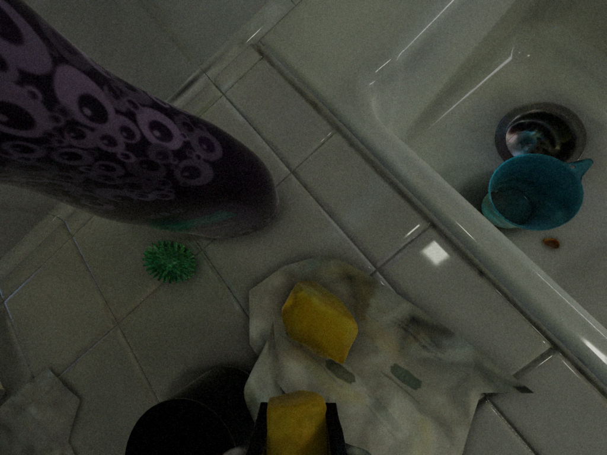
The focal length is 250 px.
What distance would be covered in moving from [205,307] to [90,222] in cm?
16.3

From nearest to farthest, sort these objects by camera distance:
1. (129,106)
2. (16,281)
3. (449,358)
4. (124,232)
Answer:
(129,106)
(449,358)
(124,232)
(16,281)

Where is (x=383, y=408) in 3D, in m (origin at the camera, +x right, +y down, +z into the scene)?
(0.057, 0.130, 0.178)

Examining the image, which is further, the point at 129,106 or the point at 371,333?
the point at 371,333

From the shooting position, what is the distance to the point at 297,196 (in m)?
0.218

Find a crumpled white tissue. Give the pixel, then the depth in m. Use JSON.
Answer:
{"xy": [262, 378], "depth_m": 0.176}

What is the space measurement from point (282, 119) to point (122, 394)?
0.965ft

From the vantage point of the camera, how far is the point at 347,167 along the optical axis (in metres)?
0.212

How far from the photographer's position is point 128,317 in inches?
9.38

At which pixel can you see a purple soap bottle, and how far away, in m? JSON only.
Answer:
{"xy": [114, 164], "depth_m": 0.086}

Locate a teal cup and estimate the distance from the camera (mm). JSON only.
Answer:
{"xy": [528, 205], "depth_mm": 351}

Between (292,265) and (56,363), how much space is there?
266mm

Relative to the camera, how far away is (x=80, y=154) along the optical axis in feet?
0.249

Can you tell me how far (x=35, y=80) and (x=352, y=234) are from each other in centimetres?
18.3

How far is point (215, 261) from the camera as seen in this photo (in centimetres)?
22.7

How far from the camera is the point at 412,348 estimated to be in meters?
0.174

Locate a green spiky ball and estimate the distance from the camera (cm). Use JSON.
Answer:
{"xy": [179, 263], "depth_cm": 20.9}

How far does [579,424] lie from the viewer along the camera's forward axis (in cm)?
15.8

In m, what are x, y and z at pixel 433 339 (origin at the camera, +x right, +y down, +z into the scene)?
(0.083, 0.072, 0.159)

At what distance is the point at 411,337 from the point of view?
0.177 m

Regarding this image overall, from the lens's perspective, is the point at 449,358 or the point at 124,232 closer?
the point at 449,358
